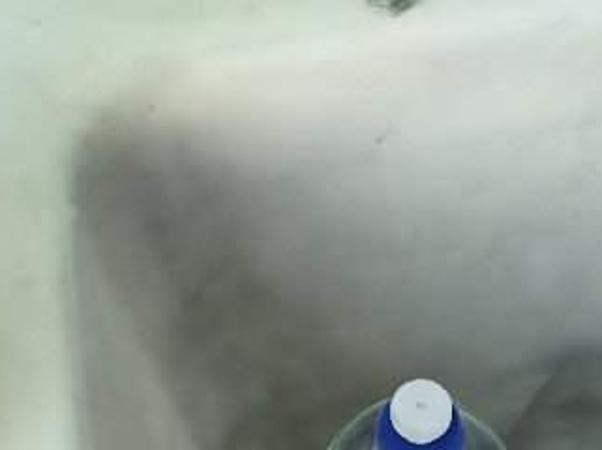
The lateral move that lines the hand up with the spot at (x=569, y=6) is 0.055 metres right.
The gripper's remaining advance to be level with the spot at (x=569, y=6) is 0.186 metres.
